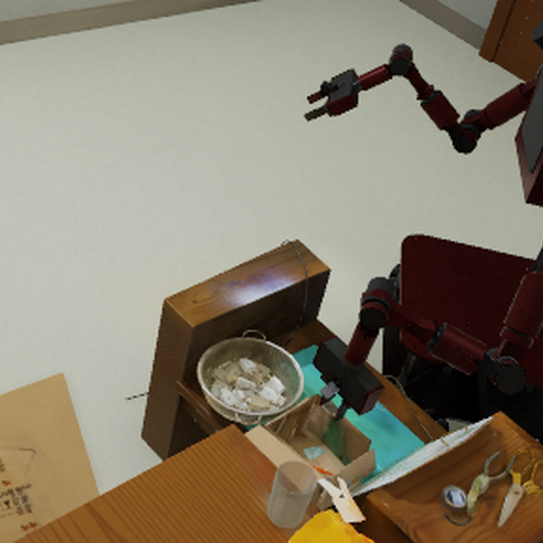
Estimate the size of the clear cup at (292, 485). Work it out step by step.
Actual span ≈ 12.7 cm
Edge pixels: (276, 525), (303, 462)
Apparent span = √((303 - 276)² + (525 - 462)²) = 69 px
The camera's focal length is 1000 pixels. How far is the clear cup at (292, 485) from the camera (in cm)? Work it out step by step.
Distance = focal length · actual span / apparent span = 1000 · 12.7 / 69 = 184.1 cm
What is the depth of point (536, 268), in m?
2.053
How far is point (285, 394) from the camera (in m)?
2.337
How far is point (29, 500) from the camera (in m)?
2.329
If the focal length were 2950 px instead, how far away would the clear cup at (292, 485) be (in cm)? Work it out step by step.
Distance = focal length · actual span / apparent span = 2950 · 12.7 / 69 = 543.0 cm
